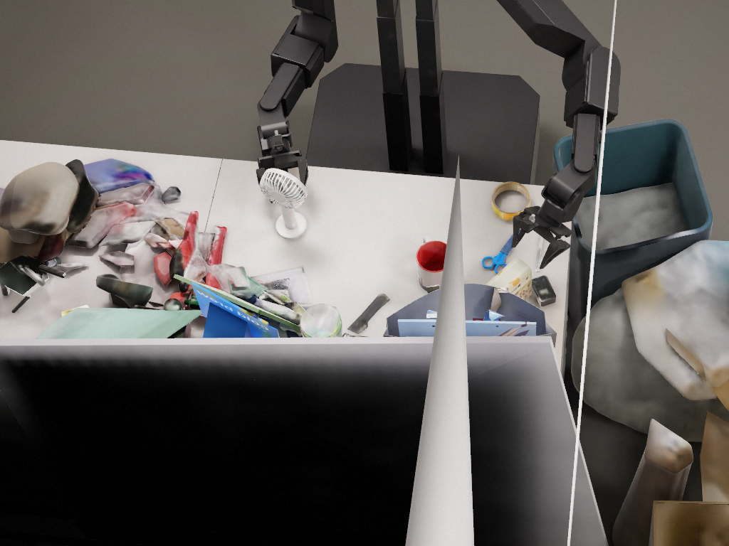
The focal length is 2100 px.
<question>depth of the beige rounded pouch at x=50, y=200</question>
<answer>About 4.73 m.</answer>
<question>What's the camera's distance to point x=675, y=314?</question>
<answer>About 4.98 m.</answer>
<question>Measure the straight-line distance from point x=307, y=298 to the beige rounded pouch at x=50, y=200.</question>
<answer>About 0.62 m.</answer>
